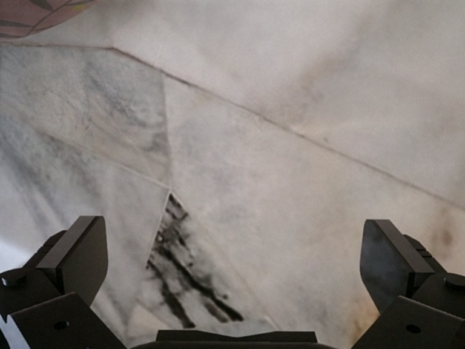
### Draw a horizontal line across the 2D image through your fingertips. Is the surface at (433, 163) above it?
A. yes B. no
A

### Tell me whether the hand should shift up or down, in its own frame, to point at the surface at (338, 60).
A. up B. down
A

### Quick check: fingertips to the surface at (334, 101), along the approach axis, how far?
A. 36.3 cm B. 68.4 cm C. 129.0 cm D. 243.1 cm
A

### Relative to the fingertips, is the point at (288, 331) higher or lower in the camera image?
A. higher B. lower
B

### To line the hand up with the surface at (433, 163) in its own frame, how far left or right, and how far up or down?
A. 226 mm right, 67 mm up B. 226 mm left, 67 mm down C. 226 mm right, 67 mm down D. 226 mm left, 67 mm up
C

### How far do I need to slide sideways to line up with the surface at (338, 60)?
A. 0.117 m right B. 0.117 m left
A

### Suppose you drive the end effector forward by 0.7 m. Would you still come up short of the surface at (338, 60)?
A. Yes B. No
B

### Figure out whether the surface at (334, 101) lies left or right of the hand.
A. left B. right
B

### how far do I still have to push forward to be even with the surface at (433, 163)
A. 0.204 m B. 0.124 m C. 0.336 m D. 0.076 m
C

